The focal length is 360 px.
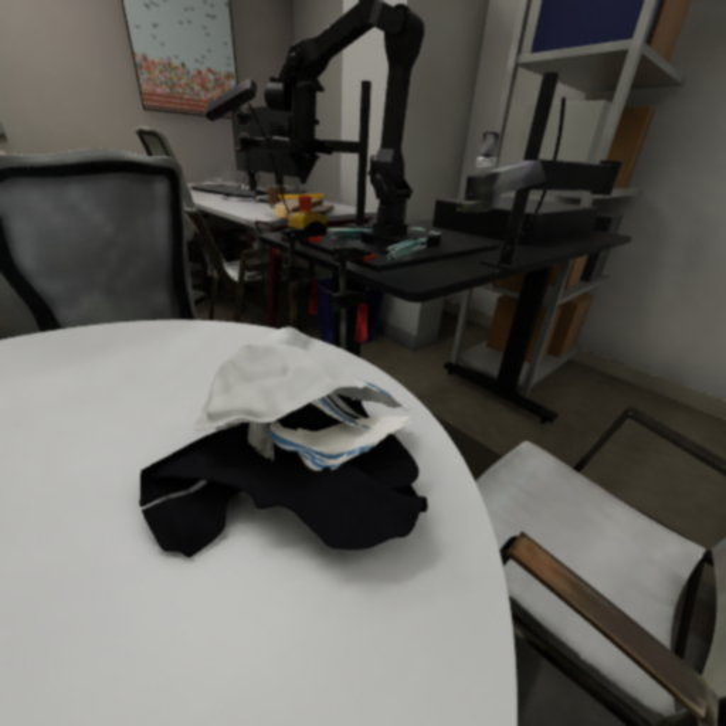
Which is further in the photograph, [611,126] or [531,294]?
[531,294]

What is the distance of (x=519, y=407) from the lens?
5.751ft

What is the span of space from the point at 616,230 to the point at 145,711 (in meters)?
2.272

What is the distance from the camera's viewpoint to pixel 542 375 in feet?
5.996

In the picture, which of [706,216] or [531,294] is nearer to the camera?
[531,294]

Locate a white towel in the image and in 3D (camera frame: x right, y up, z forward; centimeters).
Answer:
(282, 384), at (-7.5, -2.1, 34.0)

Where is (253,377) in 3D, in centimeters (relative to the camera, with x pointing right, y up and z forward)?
(-11.0, -1.5, 36.5)

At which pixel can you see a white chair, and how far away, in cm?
(550,522), 72.2 cm

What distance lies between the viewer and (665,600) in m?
0.603

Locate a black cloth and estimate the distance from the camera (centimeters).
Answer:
[355, 496], 32.2 centimeters

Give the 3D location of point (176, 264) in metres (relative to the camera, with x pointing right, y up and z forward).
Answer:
(-0.506, 0.267, 0.986)

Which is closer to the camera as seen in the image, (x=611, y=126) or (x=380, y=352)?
(x=611, y=126)

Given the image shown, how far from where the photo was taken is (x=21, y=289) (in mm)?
722

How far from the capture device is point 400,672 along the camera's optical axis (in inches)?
9.91

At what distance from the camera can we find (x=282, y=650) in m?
0.260

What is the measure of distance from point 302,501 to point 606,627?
37.9 centimetres

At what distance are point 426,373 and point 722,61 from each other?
1.740 metres

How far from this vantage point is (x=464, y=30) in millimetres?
1924

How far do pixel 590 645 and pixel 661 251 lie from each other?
74.79 inches

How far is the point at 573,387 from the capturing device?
1.941m
